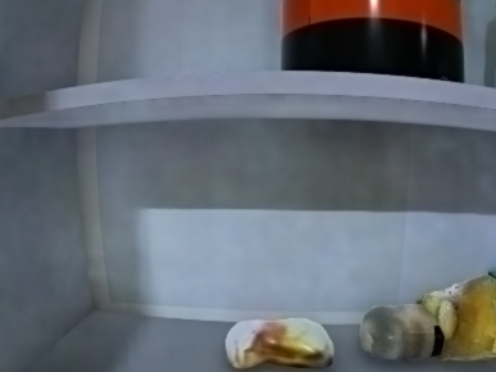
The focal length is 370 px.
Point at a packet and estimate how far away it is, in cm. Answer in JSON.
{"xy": [306, 352], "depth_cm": 40.4}
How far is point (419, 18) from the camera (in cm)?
25.8
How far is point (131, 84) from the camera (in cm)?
25.2
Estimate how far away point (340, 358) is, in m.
0.438
